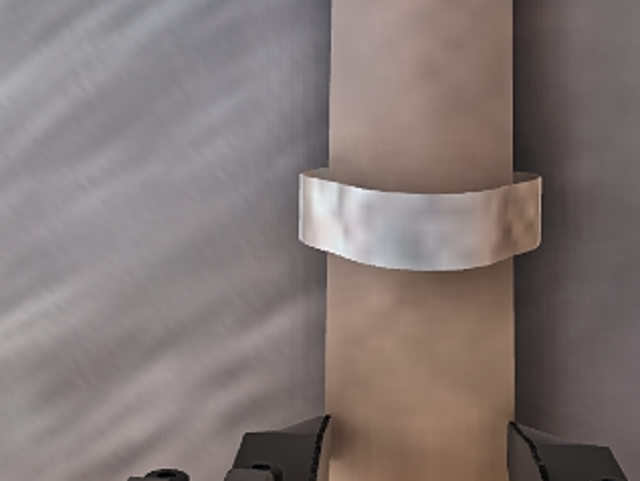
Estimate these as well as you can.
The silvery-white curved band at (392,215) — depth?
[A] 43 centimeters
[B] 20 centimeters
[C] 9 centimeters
[B]

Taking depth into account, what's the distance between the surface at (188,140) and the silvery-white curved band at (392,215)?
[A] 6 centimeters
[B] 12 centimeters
[A]

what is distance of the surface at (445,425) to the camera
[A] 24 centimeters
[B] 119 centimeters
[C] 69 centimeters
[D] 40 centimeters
[A]

